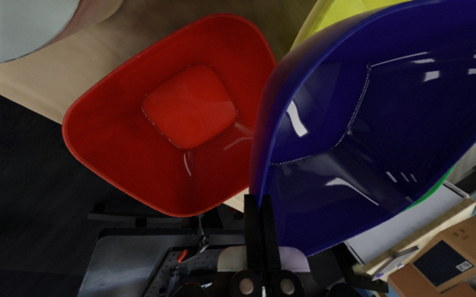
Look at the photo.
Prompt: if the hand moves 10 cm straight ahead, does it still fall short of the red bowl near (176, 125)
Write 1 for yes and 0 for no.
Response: 1

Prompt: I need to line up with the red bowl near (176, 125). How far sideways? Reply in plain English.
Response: The arm's lateral step to align the jaws with the red bowl near (176, 125) is 9 cm to the left.

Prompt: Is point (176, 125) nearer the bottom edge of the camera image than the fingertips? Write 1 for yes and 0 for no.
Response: 0.

